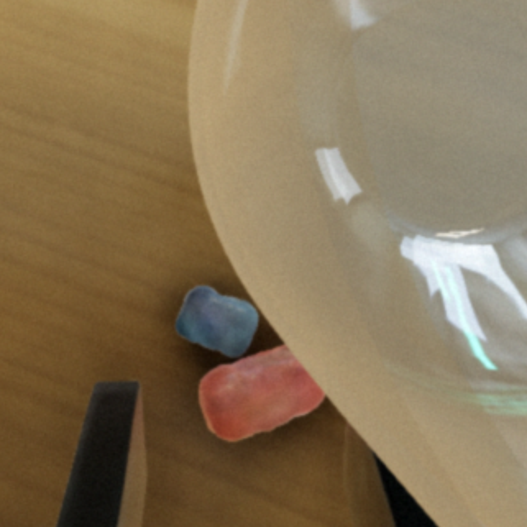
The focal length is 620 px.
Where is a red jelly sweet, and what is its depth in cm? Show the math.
Position in the image: (240, 389)
Opposite edges: (248, 356), (272, 429)
Size in pixels = sqrt((272 - 248)^2 + (429 - 356)^2) = 77 px
Physical size: about 1.3 cm
Distance = focal length * physical size / size in pixels = 620 * 1.3 / 77 = 10.5 cm
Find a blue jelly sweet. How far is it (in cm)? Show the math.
Position in the image: (232, 320)
Opposite edges: (181, 307), (252, 334)
Size in pixels = sqrt((252 - 181)^2 + (334 - 307)^2) = 76 px
Physical size: about 1.5 cm
Distance = focal length * physical size / size in pixels = 620 * 1.5 / 76 = 12.2 cm
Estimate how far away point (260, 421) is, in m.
0.110
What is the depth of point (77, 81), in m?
0.124
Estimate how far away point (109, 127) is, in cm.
12.5
